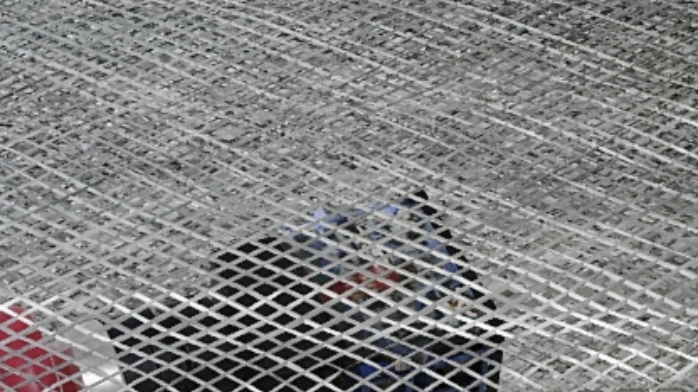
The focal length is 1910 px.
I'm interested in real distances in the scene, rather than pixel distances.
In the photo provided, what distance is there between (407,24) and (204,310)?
0.230 feet

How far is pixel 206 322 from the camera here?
0.984 feet

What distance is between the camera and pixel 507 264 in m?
0.28

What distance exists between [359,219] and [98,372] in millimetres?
46

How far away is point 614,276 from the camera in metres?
0.28

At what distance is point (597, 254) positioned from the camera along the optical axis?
27.8 centimetres

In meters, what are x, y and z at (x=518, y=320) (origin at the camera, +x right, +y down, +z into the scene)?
(0.024, 0.018, 0.270)

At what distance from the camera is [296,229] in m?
0.28

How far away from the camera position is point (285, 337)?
0.974 feet

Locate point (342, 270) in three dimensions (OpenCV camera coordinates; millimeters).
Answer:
(-1, 12, 309)

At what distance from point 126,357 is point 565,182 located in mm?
72

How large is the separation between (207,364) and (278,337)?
0.111 ft

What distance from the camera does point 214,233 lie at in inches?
19.89

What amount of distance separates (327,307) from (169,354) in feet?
0.11

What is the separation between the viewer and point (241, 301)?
0.991 ft

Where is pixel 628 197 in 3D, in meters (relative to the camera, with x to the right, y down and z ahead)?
(0.053, 0.000, 0.366)

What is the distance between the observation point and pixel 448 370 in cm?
30.4

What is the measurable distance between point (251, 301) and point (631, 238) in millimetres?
62
